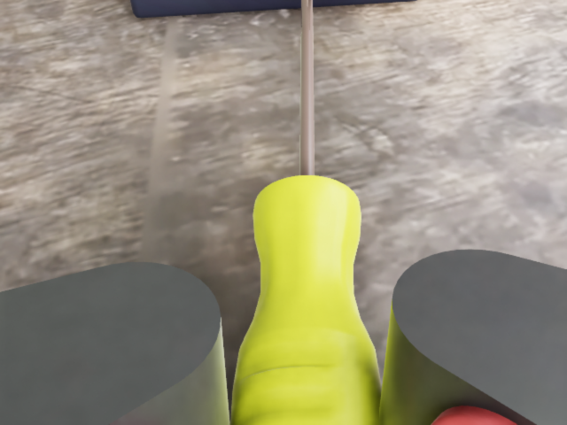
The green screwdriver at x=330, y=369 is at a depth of 0.10 m.
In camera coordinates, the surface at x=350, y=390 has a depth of 0.10 m.
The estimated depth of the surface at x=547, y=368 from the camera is 0.08 m.
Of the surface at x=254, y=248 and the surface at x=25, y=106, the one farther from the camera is the surface at x=25, y=106.
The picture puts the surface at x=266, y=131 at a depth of 0.18 m.
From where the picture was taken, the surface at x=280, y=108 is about 0.19 m away.
